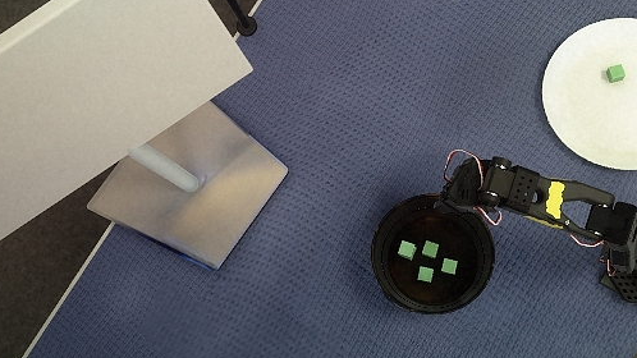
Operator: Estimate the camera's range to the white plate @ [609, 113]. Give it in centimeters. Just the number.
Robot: 106.7
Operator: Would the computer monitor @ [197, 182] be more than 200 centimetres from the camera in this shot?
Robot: no
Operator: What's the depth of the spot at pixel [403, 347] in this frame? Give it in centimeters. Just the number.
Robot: 104.0
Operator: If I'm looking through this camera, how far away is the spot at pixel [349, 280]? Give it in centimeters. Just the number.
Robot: 107.7
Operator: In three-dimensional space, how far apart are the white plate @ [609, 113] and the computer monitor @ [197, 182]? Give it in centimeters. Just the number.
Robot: 66.0
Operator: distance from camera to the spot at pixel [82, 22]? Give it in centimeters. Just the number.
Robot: 67.9
